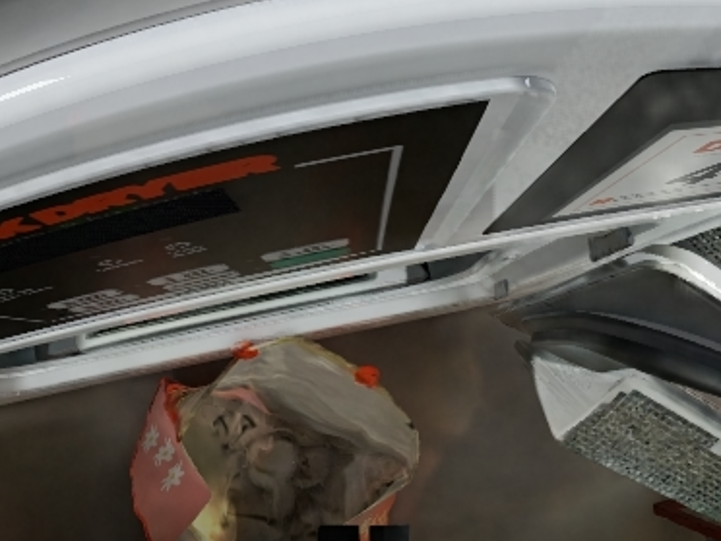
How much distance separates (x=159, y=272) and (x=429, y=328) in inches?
39.43

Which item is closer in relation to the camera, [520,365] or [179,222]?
[179,222]

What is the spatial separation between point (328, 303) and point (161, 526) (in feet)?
1.29

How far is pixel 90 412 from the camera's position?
1.14 meters

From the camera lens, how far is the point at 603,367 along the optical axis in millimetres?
650

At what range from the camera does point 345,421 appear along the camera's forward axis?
0.92 m

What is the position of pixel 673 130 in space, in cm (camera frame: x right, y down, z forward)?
(6.4, -3.0, 11.9)

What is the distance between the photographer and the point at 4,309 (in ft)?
0.54

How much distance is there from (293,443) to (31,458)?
57.2 cm

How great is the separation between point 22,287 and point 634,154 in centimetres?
15.0

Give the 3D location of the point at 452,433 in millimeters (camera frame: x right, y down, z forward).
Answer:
(168, 296, 1126)

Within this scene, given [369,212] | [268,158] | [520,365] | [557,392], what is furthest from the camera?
[520,365]

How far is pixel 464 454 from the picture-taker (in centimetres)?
112.2

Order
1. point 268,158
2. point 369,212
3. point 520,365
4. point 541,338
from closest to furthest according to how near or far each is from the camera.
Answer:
point 268,158 < point 369,212 < point 541,338 < point 520,365

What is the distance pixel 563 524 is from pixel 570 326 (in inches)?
30.98

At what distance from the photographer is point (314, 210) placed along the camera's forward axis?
138mm

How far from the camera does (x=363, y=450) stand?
1006 mm

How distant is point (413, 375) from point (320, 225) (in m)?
1.01

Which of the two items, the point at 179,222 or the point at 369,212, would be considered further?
the point at 369,212

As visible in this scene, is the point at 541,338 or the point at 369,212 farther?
the point at 541,338

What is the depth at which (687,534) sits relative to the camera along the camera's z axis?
109.7 centimetres

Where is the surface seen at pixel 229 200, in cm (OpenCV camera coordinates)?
(-2.4, -1.3, 11.5)

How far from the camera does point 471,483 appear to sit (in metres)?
1.11
